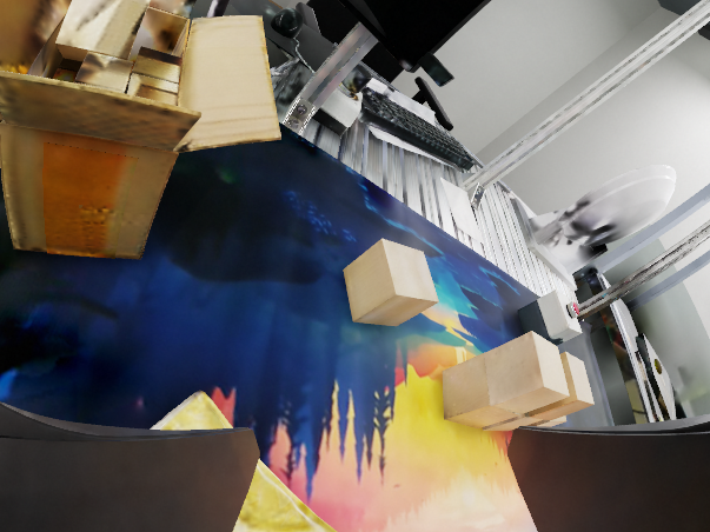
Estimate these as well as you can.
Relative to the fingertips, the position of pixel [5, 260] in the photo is higher.
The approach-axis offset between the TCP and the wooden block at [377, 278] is 224 mm.
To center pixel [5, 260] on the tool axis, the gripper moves 240 mm left and 31 mm up.
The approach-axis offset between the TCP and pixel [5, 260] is 63 mm.
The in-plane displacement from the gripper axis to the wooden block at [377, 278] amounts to 2 mm left and 40 mm down.
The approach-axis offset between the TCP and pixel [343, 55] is 361 mm.
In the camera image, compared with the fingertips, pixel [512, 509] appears lower.
